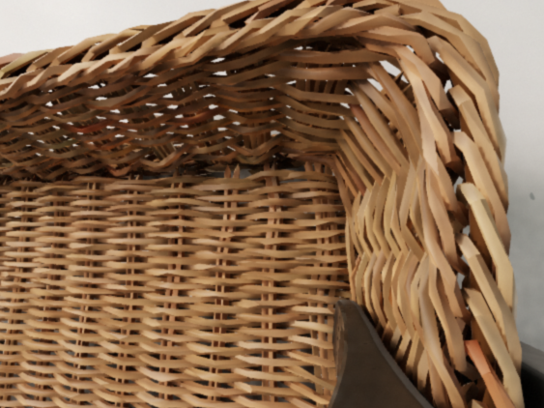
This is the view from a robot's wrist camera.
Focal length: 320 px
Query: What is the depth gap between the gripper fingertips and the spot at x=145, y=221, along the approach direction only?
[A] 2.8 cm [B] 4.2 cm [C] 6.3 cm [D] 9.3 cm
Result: B
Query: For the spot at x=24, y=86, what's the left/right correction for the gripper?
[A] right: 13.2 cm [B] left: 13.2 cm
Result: B
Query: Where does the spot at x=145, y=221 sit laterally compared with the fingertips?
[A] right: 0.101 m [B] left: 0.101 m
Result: B
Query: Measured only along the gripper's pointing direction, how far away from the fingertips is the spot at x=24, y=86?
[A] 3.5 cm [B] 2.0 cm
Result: B
